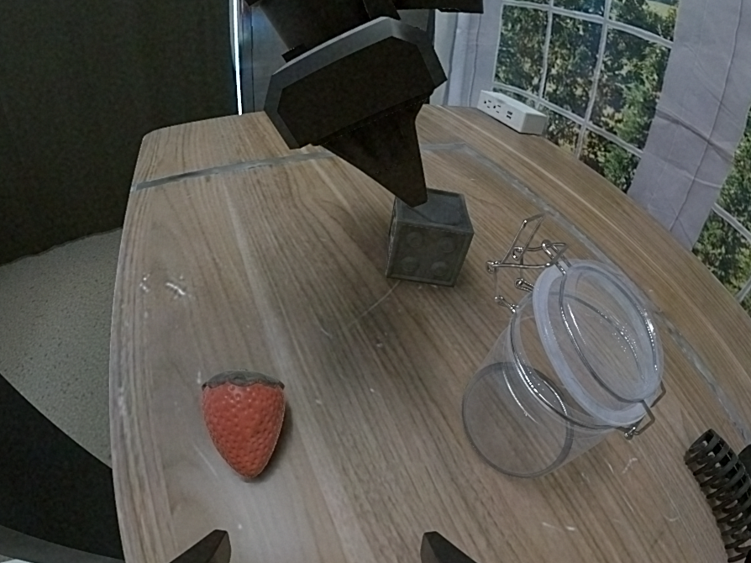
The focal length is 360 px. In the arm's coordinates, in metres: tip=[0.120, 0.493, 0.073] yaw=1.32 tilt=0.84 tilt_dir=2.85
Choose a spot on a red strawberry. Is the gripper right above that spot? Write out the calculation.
Red strawberry: at (242, 394)
Where the gripper would land: (321, 556)
Gap right in the picture ≈ -0.038 m
Gap up in the picture ≈ 0.068 m
Picture right, in the arm's axes = (cos(yaw), sin(yaw)) = (cos(1.32), sin(1.32)) = (0.248, 0.969)
Picture up, in the arm's axes = (-sin(yaw), cos(yaw)) = (-0.969, 0.248)
Move = gap right × picture right + gap up × picture up = -0.038 × (0.248, 0.969) + 0.068 × (-0.969, 0.248) = (-0.075, -0.020) m
Target = tip + move = (0.120, 0.493) + (-0.075, -0.020) = (0.045, 0.473) m
Distance to move = √((-0.075)² + (-0.020)²) = 0.078 m
Lined up (within 0.02 m)? 0.078 ≥ 0.02, so no
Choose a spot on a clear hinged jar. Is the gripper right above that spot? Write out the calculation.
Clear hinged jar: at (579, 318)
Where the gripper would land: (321, 556)
Gap right in the picture ≈ 0.092 m
Gap up in the picture ≈ 0.064 m
Picture right, in the arm's axes = (cos(yaw), sin(yaw)) = (cos(1.32), sin(1.32)) = (0.248, 0.969)
Picture up, in the arm's axes = (-sin(yaw), cos(yaw)) = (-0.969, 0.248)
Move = gap right × picture right + gap up × picture up = 0.092 × (0.248, 0.969) + 0.064 × (-0.969, 0.248) = (-0.039, 0.105) m
Target = tip + move = (0.120, 0.493) + (-0.039, 0.105) = (0.081, 0.598) m
Distance to move = √((-0.039)² + 0.105²) = 0.112 m
Lined up (within 0.02 m)? 0.112 ≥ 0.02, so no
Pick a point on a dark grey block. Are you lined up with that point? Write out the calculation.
Dark grey block: at (417, 256)
Where the gripper would land: (321, 556)
Gap right in the picture ≈ 0.065 m
Gap up in the picture ≈ 0.189 m
Picture right, in the arm's axes = (cos(yaw), sin(yaw)) = (cos(1.32), sin(1.32)) = (0.248, 0.969)
Picture up, in the arm's axes = (-sin(yaw), cos(yaw)) = (-0.969, 0.248)
Move = gap right × picture right + gap up × picture up = 0.065 × (0.248, 0.969) + 0.189 × (-0.969, 0.248) = (-0.167, 0.110) m
Target = tip + move = (0.120, 0.493) + (-0.167, 0.110) = (-0.047, 0.603) m
Distance to move = √((-0.167)² + 0.110²) = 0.200 m
Lined up (within 0.02 m)? 0.200 ≥ 0.02, so no
